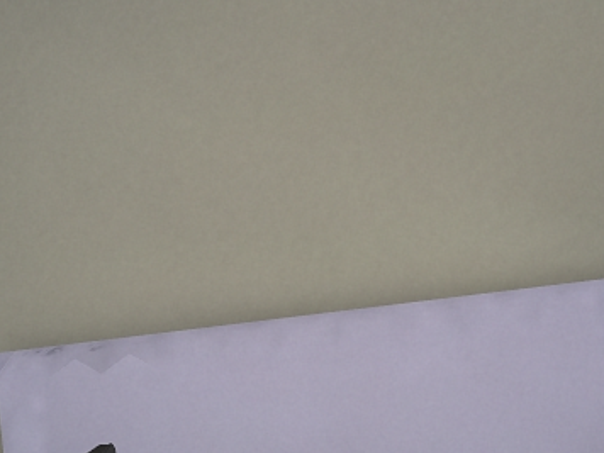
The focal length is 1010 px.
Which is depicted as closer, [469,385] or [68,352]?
[469,385]

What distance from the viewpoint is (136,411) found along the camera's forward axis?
0.227 meters

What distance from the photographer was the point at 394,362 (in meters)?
0.211

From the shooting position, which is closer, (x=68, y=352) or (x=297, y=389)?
(x=297, y=389)

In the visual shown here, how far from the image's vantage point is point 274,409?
0.712 ft

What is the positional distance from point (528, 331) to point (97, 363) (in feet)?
0.323

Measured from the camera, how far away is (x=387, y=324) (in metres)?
0.217

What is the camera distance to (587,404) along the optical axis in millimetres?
196

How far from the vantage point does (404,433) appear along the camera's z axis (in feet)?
0.678

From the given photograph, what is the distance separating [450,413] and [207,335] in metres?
0.059

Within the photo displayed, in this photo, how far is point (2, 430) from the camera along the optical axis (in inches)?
9.67

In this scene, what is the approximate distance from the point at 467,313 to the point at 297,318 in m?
0.039

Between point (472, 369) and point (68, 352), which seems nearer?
point (472, 369)

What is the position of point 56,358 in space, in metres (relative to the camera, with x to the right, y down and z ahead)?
(-0.058, 0.031, 0.243)

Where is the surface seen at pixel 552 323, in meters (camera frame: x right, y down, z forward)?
(0.050, 0.020, 0.202)

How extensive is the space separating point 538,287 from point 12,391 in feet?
0.402

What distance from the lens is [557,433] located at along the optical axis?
0.197 metres

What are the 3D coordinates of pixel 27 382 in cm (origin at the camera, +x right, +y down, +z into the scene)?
(-6.3, 3.6, 23.8)

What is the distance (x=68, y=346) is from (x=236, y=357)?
47 mm

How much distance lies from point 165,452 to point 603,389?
94mm

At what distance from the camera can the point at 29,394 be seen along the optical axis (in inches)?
9.34
